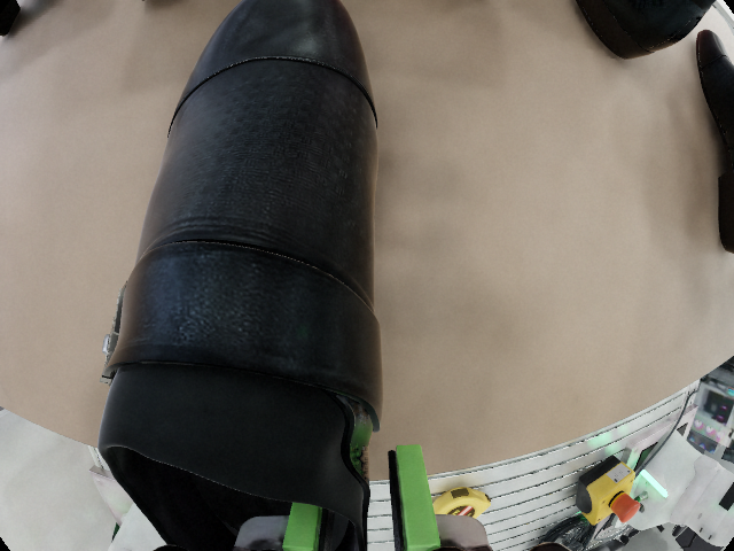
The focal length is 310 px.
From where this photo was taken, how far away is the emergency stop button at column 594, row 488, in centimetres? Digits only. 28.1
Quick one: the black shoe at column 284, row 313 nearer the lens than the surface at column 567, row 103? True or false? True.
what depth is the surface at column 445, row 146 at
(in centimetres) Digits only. 13.3
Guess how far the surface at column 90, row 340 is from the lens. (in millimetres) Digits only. 129
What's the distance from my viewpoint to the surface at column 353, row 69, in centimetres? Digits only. 8.9
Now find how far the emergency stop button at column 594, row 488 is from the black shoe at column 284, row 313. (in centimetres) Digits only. 50.4
